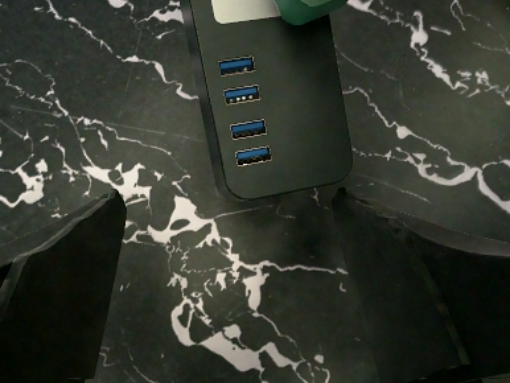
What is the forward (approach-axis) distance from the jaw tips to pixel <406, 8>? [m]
0.113 m

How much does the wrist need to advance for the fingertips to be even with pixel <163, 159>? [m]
0.042 m

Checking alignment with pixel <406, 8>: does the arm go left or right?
right

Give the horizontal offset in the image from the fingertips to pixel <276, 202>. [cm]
right 2.5 cm

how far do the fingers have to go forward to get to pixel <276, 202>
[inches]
0.6 in

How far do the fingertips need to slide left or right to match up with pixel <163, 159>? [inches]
left 1.4 in

